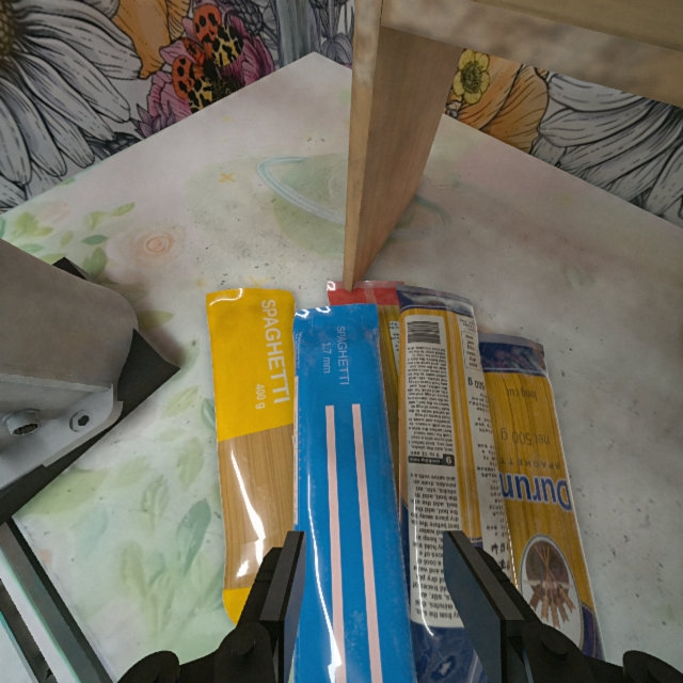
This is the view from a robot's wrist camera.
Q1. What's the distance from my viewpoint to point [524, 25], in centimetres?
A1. 8.5 cm

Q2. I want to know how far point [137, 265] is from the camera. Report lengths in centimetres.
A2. 29.6 cm

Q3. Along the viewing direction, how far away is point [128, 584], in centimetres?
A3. 18.9 cm

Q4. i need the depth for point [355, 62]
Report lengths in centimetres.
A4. 11.4 cm

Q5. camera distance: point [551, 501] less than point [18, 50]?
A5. yes

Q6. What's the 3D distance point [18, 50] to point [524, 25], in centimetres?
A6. 54.0 cm

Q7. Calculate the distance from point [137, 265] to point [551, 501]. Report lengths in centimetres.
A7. 45.1 cm

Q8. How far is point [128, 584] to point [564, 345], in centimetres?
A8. 43.3 cm

